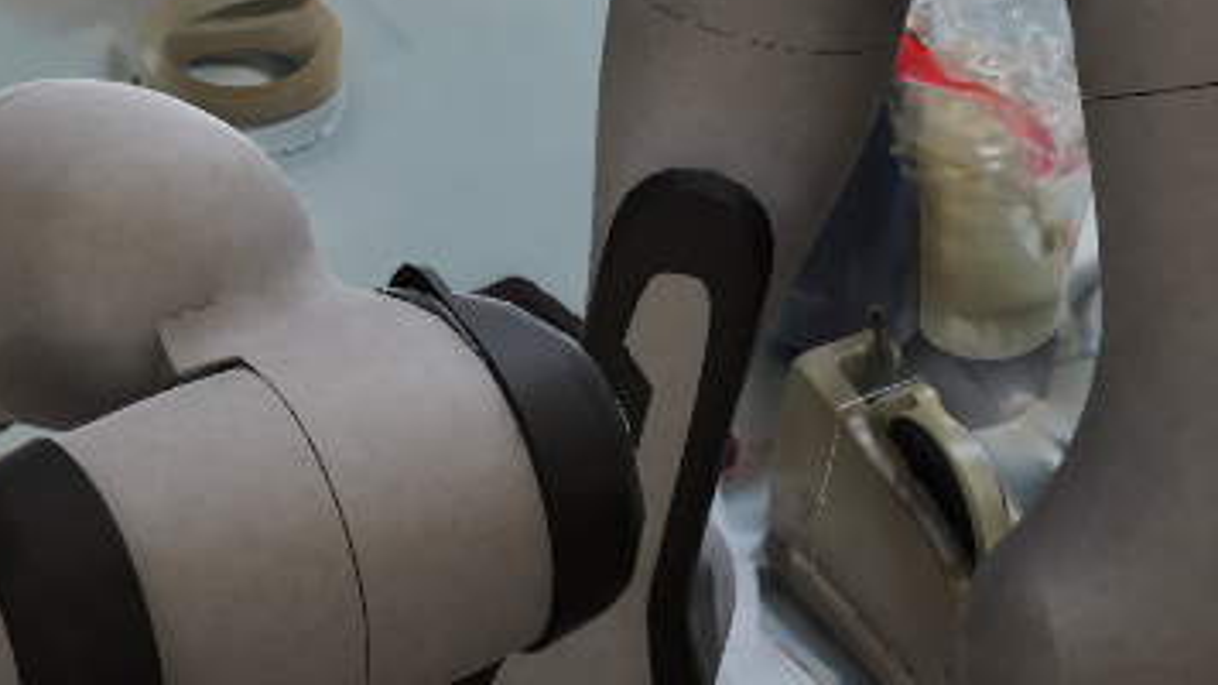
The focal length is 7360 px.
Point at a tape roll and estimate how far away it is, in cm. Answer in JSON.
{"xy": [275, 18], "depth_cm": 348.7}
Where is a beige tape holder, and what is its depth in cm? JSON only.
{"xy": [850, 539], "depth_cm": 311.8}
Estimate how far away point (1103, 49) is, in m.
2.582
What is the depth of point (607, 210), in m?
2.728
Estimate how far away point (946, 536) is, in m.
3.068
